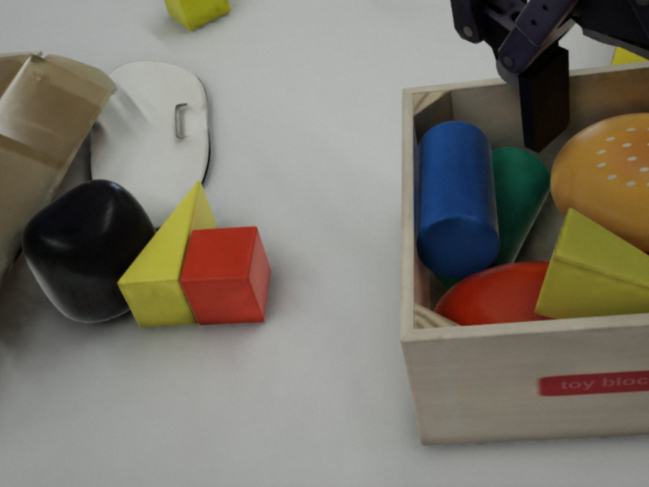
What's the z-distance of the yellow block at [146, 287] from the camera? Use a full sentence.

The z-distance from the camera to the yellow block at [146, 287] is 373 mm.

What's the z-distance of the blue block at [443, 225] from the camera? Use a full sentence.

The z-distance from the camera to the blue block at [443, 225] is 316 mm.

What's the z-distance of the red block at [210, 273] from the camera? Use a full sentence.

The z-distance from the camera to the red block at [210, 273] is 368 mm.

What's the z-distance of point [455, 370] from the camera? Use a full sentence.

The z-distance from the camera to point [455, 370] is 296 mm.

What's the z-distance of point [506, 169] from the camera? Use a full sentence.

The z-distance from the camera to point [506, 169] is 372 mm.

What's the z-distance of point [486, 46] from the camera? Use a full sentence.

The z-distance from the camera to point [486, 46] is 492 mm.

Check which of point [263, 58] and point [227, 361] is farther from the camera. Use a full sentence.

Given point [263, 58] and point [227, 361], the farther one from the lens is point [263, 58].

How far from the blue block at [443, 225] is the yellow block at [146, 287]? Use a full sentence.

The segment joining the yellow block at [146, 287] and the blue block at [443, 225] has a length of 129 mm.

